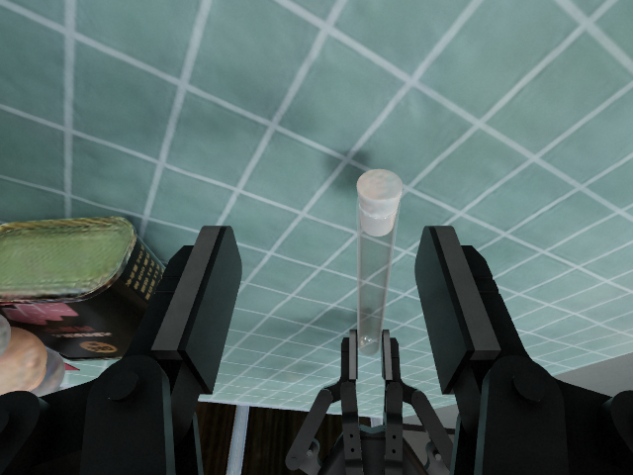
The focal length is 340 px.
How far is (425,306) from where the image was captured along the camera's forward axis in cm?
9.4

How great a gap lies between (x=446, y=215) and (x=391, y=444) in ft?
0.567

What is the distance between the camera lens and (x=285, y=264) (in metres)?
0.249

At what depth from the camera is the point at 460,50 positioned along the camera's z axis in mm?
123

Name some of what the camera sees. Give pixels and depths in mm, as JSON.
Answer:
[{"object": "clear glass tube", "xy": [369, 251], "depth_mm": 173}]

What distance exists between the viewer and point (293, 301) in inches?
11.65

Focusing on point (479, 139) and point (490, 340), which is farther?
point (479, 139)

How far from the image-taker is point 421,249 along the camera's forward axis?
0.097 meters

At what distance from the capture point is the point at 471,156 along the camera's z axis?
0.164 metres

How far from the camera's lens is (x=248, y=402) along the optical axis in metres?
0.594

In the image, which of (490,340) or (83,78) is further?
(83,78)

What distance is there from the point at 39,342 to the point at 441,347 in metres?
0.228

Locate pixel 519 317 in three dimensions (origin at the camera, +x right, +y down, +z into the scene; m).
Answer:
(0.187, 0.073, 0.312)

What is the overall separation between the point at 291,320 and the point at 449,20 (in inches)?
10.66

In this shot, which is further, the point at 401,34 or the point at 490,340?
the point at 401,34

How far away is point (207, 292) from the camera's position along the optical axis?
3.13 inches

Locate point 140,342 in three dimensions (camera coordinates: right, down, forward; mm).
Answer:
(-36, 22, 75)

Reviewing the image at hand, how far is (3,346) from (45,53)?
140mm
